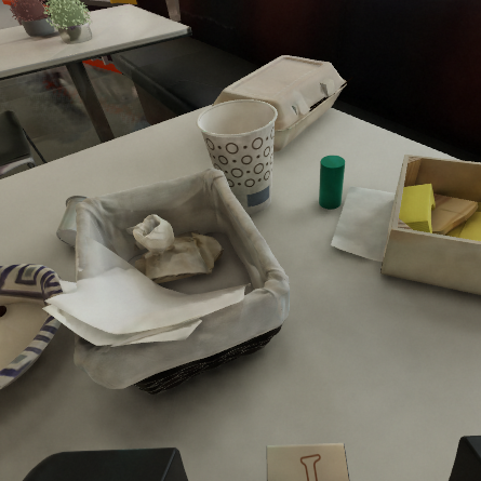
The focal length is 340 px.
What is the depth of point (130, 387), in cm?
28.1
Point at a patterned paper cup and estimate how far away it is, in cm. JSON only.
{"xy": [250, 145], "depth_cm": 35.3}
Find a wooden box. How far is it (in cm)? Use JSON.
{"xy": [419, 263], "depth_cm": 31.7}
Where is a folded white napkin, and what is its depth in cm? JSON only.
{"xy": [117, 315], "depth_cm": 21.8}
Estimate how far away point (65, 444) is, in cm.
25.3
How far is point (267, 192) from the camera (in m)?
0.419
